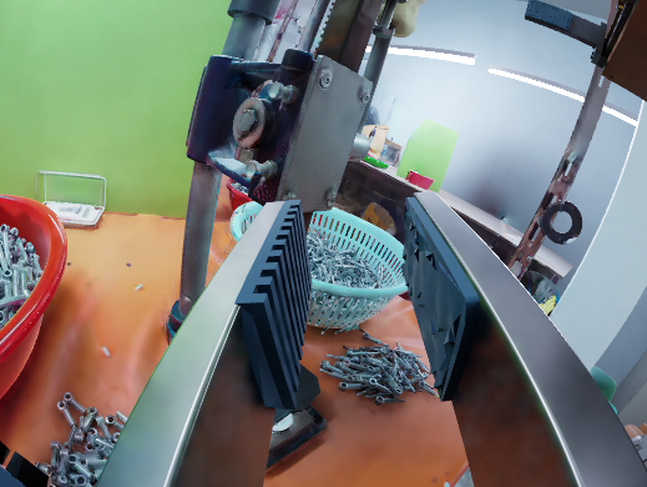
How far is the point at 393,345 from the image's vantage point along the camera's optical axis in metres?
0.428

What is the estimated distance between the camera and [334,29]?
147mm

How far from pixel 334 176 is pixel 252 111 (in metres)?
0.066

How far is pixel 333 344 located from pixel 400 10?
1.253 ft

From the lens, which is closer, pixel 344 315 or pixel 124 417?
pixel 124 417

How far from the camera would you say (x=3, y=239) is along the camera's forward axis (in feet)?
0.597

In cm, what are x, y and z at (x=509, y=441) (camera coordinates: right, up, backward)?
(1.9, -2.1, -2.3)

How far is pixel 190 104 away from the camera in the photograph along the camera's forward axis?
48.2cm

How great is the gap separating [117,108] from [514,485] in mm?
616

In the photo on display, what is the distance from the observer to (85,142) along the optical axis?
0.419 meters

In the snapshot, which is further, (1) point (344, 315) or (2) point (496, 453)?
(1) point (344, 315)

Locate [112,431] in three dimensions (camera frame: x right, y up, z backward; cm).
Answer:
(-18.1, -15.6, -18.1)

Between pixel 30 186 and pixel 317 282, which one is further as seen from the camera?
pixel 30 186

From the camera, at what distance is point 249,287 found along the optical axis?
40 millimetres

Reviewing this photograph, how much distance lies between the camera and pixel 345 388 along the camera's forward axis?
0.317m

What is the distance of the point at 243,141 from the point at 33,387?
0.293 m

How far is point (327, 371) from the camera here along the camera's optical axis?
0.335m
